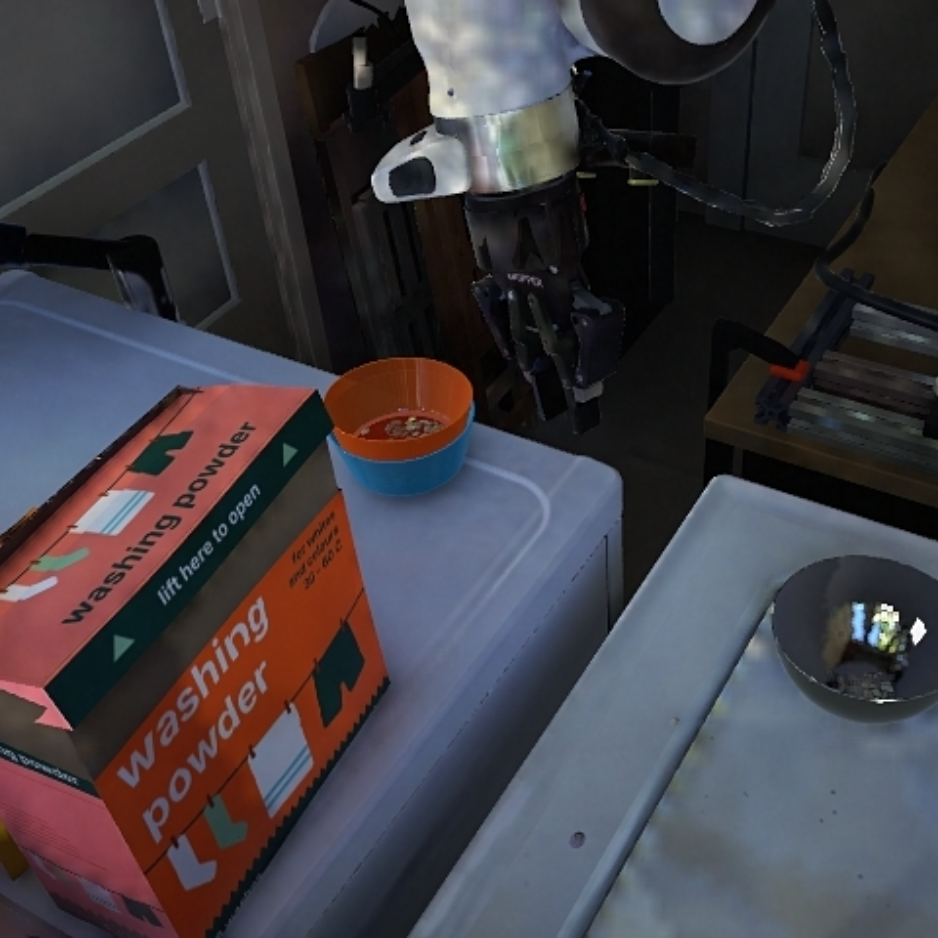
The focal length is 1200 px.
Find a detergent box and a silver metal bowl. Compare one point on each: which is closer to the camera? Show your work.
Detergent box: at (137, 710), depth ≈ 56.8 cm
Silver metal bowl: at (854, 598), depth ≈ 80.2 cm
Depths: 56.8 < 80.2
Closer: detergent box
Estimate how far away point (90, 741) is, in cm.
54.1
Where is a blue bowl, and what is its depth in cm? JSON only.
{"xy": [407, 473], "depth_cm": 92.2}
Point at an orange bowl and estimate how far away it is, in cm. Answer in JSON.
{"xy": [409, 395], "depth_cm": 100.4}
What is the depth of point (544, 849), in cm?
71.2
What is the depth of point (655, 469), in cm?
233.7
